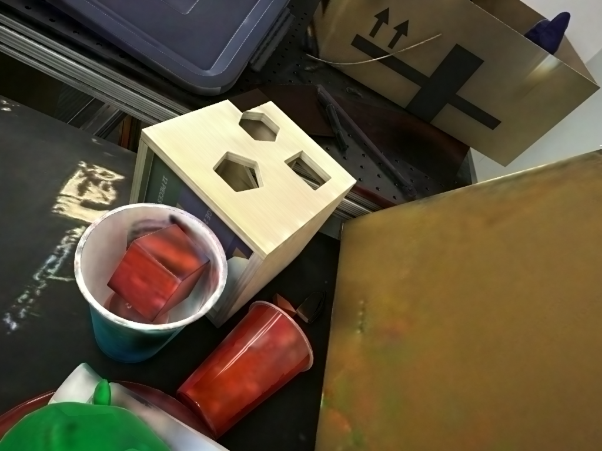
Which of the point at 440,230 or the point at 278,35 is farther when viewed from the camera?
the point at 278,35

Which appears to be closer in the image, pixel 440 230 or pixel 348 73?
pixel 440 230

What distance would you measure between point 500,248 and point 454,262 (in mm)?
43

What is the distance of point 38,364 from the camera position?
1.015 feet

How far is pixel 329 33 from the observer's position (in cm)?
58.9

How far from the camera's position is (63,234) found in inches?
14.82

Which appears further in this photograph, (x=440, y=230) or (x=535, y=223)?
(x=440, y=230)

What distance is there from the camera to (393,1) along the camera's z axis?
0.540 metres

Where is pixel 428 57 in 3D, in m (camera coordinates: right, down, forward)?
(0.187, -0.247, 0.581)

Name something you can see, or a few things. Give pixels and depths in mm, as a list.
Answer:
- wooden shape sorter box [176, 149]: 309 mm
- red cup [221, 383]: 298 mm
- red block [162, 274]: 265 mm

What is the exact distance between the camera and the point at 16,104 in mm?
437

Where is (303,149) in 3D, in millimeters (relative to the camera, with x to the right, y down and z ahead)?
(3, -72, 377)

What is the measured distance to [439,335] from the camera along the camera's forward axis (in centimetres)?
33.9

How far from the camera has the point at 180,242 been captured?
291 mm

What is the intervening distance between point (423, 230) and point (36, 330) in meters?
0.373

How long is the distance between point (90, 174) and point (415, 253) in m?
0.356

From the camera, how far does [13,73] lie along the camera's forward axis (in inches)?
29.28

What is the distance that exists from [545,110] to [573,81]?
0.051 metres
